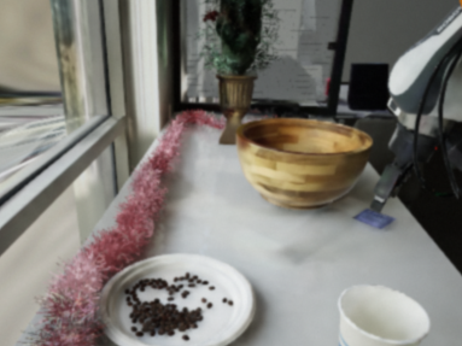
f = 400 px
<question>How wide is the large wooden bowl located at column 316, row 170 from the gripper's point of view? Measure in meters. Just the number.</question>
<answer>0.259</answer>
